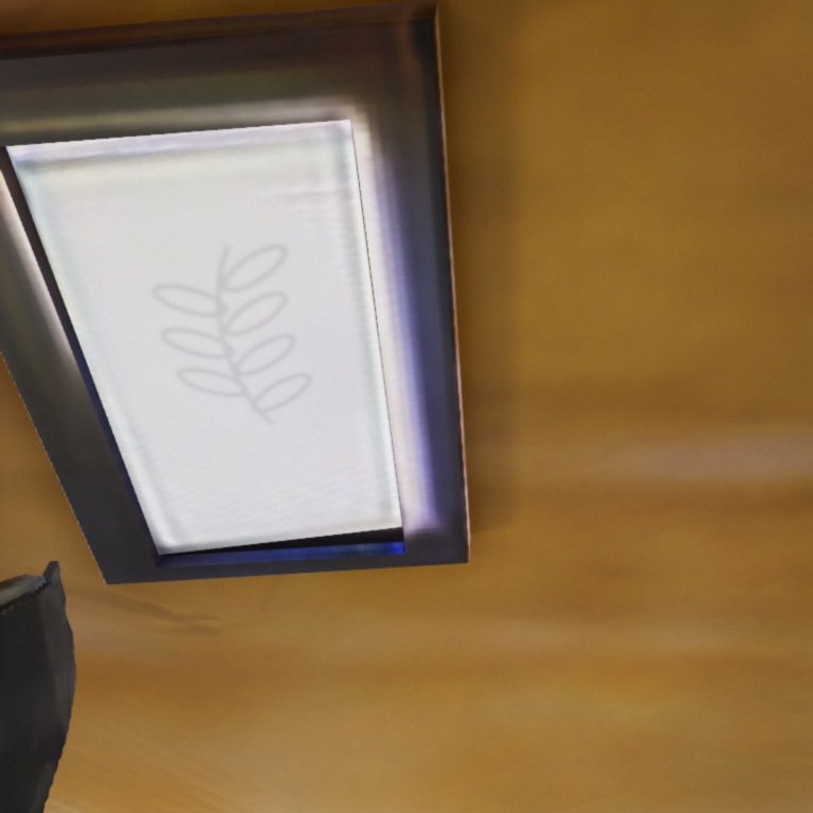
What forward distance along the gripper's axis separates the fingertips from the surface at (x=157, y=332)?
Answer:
13.2 cm
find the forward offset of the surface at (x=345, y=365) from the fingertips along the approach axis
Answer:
13.5 cm
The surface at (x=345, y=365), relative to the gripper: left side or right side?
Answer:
Left
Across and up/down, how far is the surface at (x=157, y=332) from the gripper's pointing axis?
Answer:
Left: 6.4 cm; down: 1.3 cm
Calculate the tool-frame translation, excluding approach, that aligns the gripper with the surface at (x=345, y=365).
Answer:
Left: 2.0 cm; down: 2.3 cm
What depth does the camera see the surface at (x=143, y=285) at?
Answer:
20.4 cm
